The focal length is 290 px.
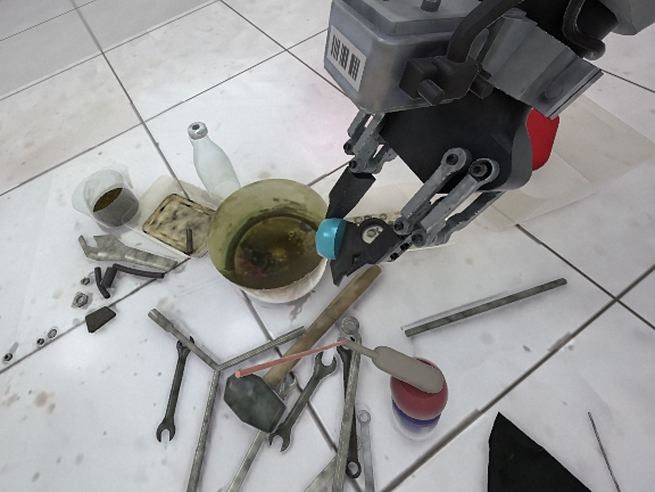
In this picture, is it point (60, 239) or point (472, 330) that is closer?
point (472, 330)

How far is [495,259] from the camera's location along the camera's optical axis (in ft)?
1.444

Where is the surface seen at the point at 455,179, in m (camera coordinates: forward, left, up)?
(0.149, -0.059, 0.032)

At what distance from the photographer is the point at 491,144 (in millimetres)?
136

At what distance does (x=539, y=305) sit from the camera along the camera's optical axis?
0.410 meters

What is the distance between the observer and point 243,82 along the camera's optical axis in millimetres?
650

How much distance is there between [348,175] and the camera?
0.203 meters

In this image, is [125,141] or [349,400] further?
[125,141]

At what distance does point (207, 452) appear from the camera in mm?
323

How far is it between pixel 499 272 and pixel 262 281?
1.075ft

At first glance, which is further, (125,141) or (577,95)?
(125,141)

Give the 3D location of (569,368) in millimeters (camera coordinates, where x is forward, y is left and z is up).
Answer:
(376, -270, -140)

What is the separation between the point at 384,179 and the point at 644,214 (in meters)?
0.350

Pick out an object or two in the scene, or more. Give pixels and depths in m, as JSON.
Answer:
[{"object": "wooden handled hammer", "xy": [249, 390], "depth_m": 0.328}, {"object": "dirty bucket", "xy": [247, 253], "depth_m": 0.437}, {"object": "large ring spanner", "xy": [351, 384], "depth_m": 0.345}, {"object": "teal rounded cap", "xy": [332, 244], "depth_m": 0.213}, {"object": "grimy rectangular tray", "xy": [173, 219], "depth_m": 0.473}]

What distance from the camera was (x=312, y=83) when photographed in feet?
2.091

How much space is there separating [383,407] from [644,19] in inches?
14.09

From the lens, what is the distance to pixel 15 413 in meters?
0.332

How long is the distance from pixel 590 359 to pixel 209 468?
45.7cm
